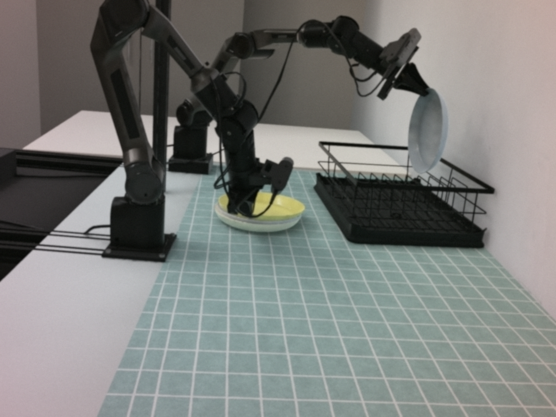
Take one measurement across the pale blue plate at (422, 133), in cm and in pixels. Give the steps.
Physical span ≈ 18.5 cm
Edge pixels: (423, 173), (433, 89)
Span in pixels = sqrt((433 - 423)^2 + (173 - 89)^2) = 85 px
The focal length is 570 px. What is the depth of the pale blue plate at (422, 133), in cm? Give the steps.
Distance from the camera = focal length * physical span / span in pixels = 570 * 18.5 / 85 = 124.1 cm
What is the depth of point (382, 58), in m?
1.22
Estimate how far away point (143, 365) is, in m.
0.70
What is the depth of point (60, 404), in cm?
62.1
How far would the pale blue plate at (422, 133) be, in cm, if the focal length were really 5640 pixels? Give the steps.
Distance from the camera = focal length * physical span / span in pixels = 5640 * 18.5 / 85 = 1227.5 cm
